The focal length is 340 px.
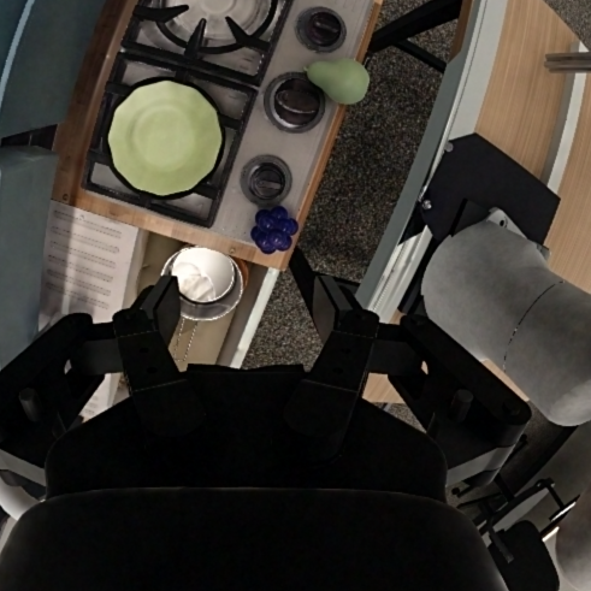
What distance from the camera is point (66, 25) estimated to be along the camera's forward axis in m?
0.130

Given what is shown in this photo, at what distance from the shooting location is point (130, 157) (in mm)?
245

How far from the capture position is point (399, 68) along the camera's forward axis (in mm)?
737

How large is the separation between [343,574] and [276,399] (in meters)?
0.057

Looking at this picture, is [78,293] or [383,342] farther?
[78,293]

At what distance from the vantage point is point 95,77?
0.231 meters

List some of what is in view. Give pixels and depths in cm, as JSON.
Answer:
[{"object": "light green plate", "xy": [184, 139], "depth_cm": 25.0}, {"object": "green pear", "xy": [349, 72], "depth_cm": 23.2}, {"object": "blue fruit", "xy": [277, 223], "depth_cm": 29.9}, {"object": "knob", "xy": [300, 96], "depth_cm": 25.2}]

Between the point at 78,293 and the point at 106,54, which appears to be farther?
the point at 78,293

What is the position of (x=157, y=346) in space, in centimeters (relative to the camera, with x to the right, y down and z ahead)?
(-3.5, 1.4, 8.1)

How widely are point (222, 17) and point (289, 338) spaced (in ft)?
3.048

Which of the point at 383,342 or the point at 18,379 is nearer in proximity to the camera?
the point at 18,379

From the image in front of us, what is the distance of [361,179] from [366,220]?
4.68 inches

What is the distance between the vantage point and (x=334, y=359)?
0.083 metres

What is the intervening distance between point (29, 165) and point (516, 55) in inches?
21.19

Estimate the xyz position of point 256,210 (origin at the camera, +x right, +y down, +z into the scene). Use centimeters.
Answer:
(-3.7, -8.2, 31.4)

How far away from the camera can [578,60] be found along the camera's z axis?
234 millimetres

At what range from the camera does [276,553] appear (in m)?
0.022

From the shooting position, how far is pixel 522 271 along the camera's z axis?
278 mm
